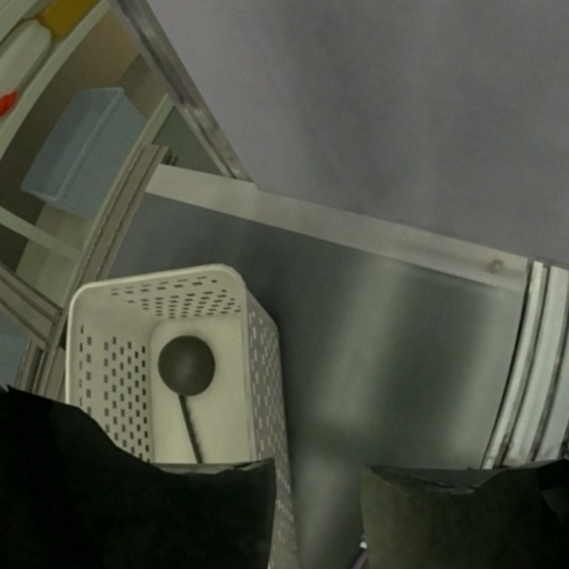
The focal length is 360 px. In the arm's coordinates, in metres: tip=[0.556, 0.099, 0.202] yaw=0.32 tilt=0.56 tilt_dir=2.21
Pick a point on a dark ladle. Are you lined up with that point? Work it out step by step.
Dark ladle: pixel (179, 371)
Spot straight below the gripper: (372, 399)
Gap right in the picture ≈ -0.172 m
Gap up in the picture ≈ 0.019 m
Picture right, in the arm's axes = (cos(yaw), sin(yaw)) = (cos(0.32), sin(0.32)) = (0.949, 0.315)
Picture up, in the arm's axes = (-sin(yaw), cos(yaw)) = (-0.315, 0.949)
Move = gap right × picture right + gap up × picture up = -0.172 × (0.949, 0.315) + 0.019 × (-0.315, 0.949) = (-0.169, -0.036) m
Goal = tip + move = (0.556, 0.099) + (-0.169, -0.036) = (0.387, 0.063) m
Length of the move = √((-0.169)² + (-0.036)²) = 0.173 m
Lined up (within 0.02 m)? 0.173 ≥ 0.02, so no
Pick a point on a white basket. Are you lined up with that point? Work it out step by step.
White basket: pixel (248, 357)
Spot straight below the gripper: (372, 399)
Gap right in the picture ≈ -0.070 m
Gap up in the picture ≈ 0.032 m
Picture right, in the arm's axes = (cos(yaw), sin(yaw)) = (cos(0.32), sin(0.32)) = (0.949, 0.315)
Picture up, in the arm's axes = (-sin(yaw), cos(yaw)) = (-0.315, 0.949)
Move = gap right × picture right + gap up × picture up = -0.070 × (0.949, 0.315) + 0.032 × (-0.315, 0.949) = (-0.077, 0.008) m
Goal = tip + move = (0.556, 0.099) + (-0.077, 0.008) = (0.479, 0.107) m
Length of the move = √((-0.077)² + 0.008²) = 0.077 m
Lined up (within 0.02 m)? 0.077 ≥ 0.02, so no
